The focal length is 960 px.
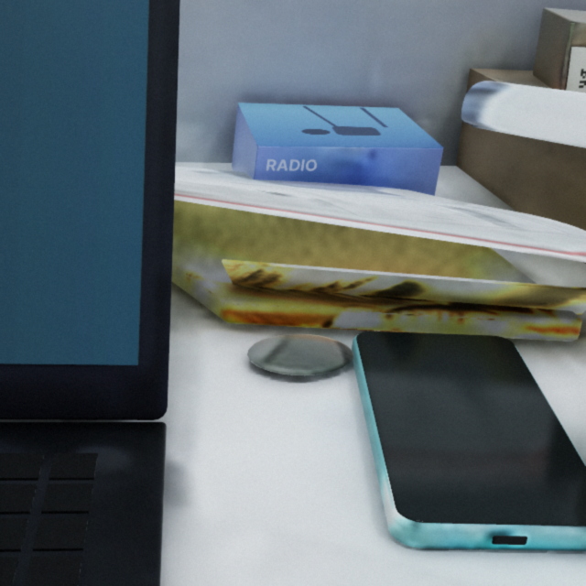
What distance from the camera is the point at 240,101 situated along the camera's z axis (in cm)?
73.4

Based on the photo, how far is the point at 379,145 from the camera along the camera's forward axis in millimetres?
632

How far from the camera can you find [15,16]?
1.129 feet

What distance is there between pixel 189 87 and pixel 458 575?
49.9 cm

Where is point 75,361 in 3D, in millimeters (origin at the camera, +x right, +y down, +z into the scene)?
(-79, 25, 350)

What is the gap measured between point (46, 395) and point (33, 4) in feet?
0.464

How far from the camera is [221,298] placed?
0.471m

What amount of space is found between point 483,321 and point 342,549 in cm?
18.9

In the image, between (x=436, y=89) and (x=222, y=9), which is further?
(x=436, y=89)

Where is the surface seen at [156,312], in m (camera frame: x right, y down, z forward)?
(-0.051, 0.007, 0.354)

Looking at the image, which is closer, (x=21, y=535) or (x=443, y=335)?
(x=21, y=535)

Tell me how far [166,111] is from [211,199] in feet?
0.233

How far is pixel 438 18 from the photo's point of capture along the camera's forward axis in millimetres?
743

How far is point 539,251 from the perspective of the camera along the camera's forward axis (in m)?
0.409

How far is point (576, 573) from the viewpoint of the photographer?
312 mm

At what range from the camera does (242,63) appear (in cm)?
72.3

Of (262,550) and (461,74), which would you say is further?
(461,74)
